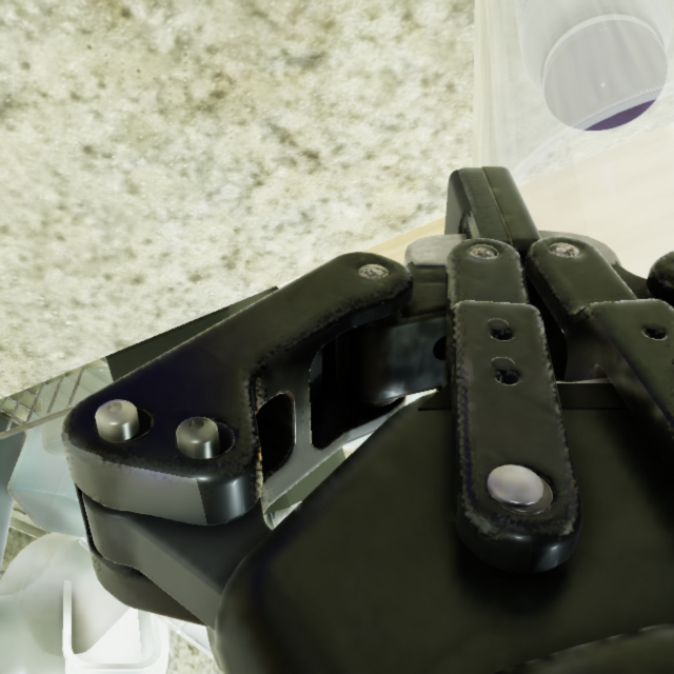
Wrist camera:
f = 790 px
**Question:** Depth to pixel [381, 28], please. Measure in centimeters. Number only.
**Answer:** 37.0

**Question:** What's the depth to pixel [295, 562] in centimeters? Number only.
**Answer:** 7.7

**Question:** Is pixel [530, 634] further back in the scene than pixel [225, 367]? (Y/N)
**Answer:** N

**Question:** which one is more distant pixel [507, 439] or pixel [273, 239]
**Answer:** pixel [273, 239]

